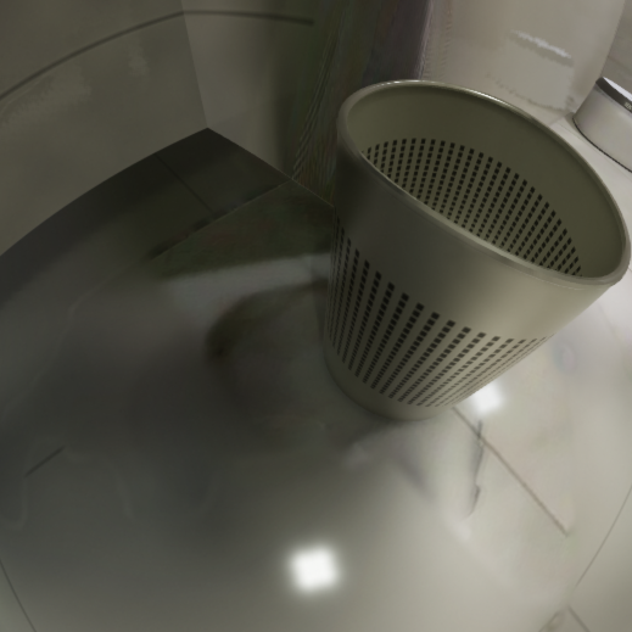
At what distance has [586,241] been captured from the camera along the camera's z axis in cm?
19.2

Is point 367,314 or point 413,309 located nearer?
point 413,309

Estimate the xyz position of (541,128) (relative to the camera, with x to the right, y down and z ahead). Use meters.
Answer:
(0.184, -0.149, 0.199)

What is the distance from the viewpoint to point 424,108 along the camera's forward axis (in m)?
0.236

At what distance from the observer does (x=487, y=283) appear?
13.6cm

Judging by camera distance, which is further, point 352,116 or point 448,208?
point 448,208

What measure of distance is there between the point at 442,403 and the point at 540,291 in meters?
0.196

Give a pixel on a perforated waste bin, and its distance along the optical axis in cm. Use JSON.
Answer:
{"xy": [419, 331], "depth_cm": 19.6}

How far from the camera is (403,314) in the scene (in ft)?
0.635

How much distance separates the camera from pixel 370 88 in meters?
0.193

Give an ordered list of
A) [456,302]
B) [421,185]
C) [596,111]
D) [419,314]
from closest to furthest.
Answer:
[456,302] < [419,314] < [421,185] < [596,111]

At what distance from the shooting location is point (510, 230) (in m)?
0.289

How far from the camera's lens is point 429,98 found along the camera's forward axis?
227mm

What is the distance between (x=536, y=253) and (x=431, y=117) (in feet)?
0.504

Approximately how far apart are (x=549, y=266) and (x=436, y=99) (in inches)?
6.71

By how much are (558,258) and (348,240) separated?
18.9 cm

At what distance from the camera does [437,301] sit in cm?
16.5

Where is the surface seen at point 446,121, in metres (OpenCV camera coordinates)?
(0.117, -0.170, 0.246)
